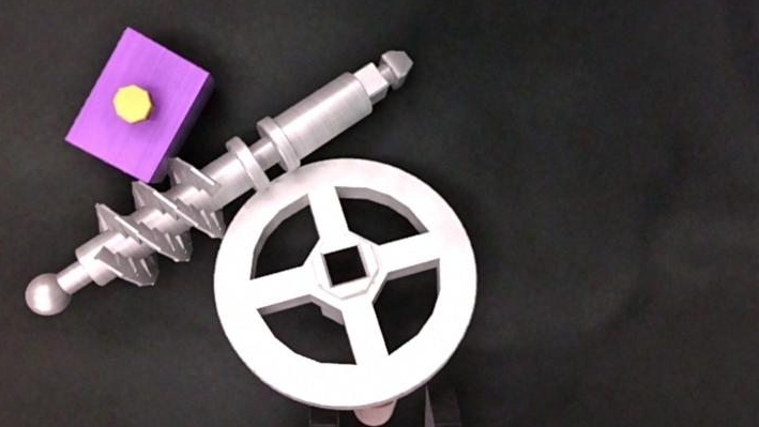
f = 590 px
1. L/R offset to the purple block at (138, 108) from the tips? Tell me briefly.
It's 63 millimetres left.
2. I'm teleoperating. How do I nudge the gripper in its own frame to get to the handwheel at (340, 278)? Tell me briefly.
Move 12 millimetres left, 36 millimetres up and 16 millimetres forward.
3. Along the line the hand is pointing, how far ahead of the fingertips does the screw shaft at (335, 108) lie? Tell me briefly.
About 25 millimetres.
